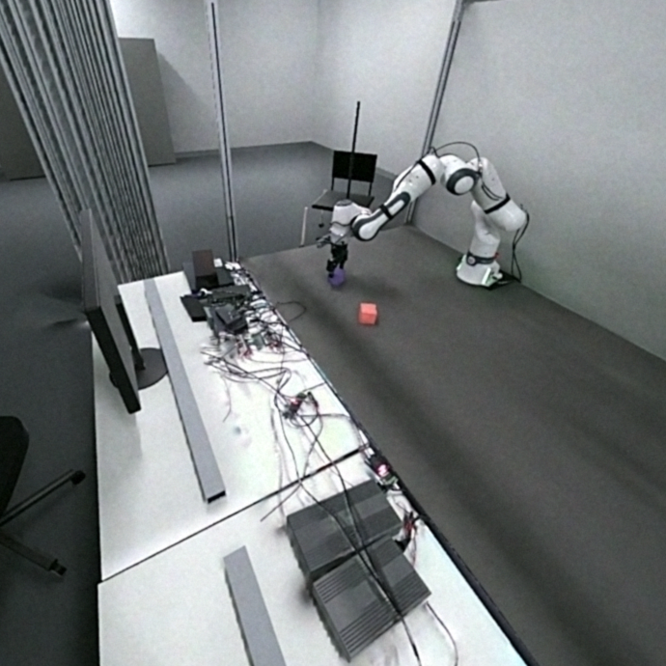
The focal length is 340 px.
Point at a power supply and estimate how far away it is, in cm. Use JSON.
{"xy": [346, 612], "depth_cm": 63.6}
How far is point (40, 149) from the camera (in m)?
2.026
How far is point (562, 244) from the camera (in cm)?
148.9
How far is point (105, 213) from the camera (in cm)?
242.9
